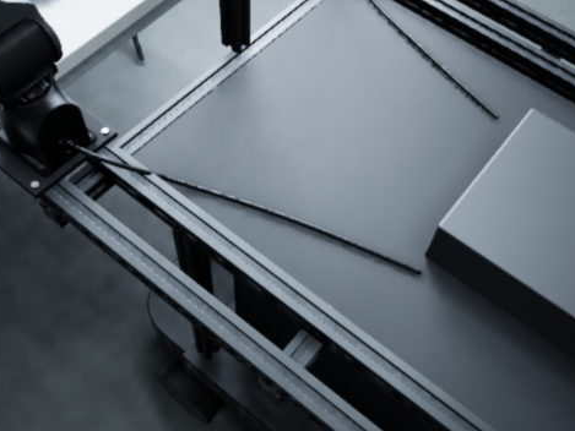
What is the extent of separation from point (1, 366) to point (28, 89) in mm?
906

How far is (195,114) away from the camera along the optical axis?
0.852m

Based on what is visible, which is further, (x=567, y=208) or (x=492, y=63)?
(x=492, y=63)

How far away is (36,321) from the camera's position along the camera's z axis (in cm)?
145.1

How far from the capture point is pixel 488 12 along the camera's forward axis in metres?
0.983

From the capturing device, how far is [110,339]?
4.713 ft

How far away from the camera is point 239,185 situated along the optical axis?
2.614 ft

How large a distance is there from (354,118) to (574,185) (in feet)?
0.954

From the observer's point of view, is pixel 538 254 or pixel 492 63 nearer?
pixel 538 254

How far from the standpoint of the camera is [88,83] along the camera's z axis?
1.820m

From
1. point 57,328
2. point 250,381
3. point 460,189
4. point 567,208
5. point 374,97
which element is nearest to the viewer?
point 567,208

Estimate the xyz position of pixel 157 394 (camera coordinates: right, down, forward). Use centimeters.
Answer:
(-27.3, 37.9, 137.8)

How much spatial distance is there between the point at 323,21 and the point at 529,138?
36.4 cm

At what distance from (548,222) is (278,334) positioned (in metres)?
0.498

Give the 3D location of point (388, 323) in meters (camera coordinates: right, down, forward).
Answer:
(0.112, 0.120, 0.710)

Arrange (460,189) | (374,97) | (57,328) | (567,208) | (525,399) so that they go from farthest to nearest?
(57,328) > (374,97) > (460,189) > (567,208) > (525,399)

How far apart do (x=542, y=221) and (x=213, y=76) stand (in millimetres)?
479

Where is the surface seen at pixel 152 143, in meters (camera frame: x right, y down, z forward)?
(-0.171, -0.091, 0.824)

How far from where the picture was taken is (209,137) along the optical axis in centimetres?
83.3

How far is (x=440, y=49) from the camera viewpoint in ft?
3.083

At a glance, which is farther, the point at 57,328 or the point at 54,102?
the point at 57,328

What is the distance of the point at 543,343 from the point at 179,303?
40.2 cm

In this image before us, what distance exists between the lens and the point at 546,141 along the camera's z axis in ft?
2.519
